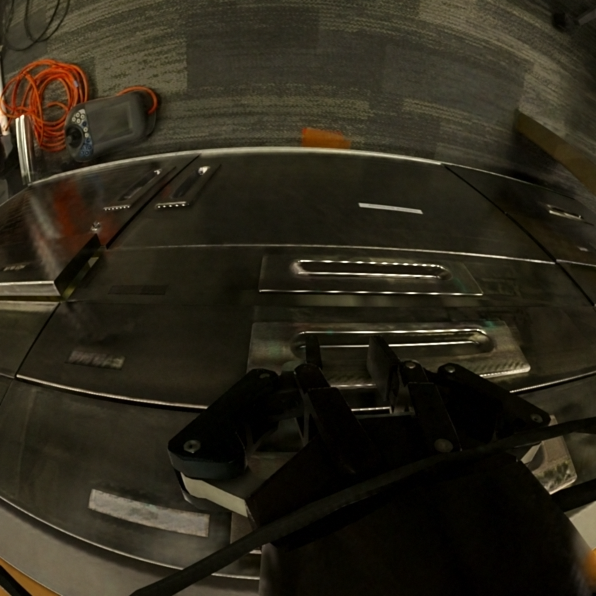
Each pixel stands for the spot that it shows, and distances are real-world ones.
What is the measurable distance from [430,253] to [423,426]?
249 millimetres

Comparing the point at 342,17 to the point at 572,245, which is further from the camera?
the point at 342,17

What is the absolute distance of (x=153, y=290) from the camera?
23.0 cm

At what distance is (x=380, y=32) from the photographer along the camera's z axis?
1.741 ft

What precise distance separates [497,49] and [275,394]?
3.412 ft

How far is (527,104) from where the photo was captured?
599 millimetres

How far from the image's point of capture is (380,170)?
51.3 cm

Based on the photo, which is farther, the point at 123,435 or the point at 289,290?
the point at 289,290

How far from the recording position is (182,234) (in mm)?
304

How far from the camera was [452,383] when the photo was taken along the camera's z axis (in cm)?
11.4

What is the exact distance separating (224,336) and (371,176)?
41.1cm

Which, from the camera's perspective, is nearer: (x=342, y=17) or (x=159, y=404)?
(x=159, y=404)

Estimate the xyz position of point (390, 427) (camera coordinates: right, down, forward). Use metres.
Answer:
(0.031, 0.043, 0.089)

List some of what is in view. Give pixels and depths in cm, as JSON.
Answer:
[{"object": "teach pendant", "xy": [125, 121], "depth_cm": 60.0}, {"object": "cabinet panel", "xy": [190, 214], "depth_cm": 34.4}]

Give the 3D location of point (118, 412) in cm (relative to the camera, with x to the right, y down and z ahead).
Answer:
(-10.5, 6.7, 14.2)

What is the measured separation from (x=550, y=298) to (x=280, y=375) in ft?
0.996

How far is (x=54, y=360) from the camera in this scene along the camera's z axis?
0.164 meters

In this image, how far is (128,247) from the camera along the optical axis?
28.5cm
